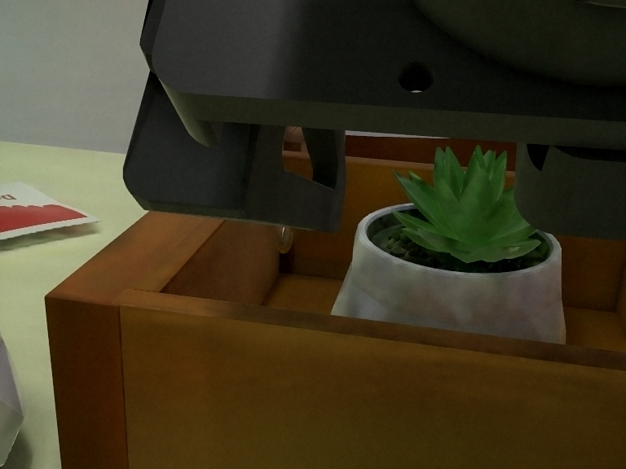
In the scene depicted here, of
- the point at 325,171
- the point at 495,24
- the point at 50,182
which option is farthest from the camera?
the point at 50,182

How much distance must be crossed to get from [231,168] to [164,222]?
0.303 ft

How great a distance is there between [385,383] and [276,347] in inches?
0.91

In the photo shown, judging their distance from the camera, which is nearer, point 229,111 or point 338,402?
point 229,111

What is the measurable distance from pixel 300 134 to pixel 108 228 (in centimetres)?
9.5

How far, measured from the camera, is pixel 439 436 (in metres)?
0.154

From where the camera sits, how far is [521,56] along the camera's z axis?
0.079 metres

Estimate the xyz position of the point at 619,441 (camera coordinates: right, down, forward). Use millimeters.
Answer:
(59, 40, 146)

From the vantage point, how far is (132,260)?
0.588 ft

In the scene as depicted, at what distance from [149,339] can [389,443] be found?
54 mm

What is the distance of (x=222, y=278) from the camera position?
0.210 m

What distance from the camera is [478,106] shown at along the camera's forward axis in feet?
0.264

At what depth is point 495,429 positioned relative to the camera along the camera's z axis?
5.93 inches

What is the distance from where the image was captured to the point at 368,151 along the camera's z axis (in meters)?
0.397

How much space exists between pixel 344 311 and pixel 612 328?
0.102 meters

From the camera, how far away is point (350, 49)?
85 mm

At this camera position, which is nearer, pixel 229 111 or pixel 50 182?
pixel 229 111

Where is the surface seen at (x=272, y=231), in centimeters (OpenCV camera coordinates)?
(-1.4, -0.1, 26.6)

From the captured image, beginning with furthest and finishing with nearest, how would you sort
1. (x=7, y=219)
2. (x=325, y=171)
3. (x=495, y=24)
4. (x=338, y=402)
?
1. (x=7, y=219)
2. (x=325, y=171)
3. (x=338, y=402)
4. (x=495, y=24)

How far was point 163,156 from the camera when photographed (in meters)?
0.117

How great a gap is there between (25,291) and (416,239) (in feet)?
0.482

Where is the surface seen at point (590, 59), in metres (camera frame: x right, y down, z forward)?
(0.028, -0.018, 0.076)

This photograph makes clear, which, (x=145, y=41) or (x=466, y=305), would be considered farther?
(x=466, y=305)
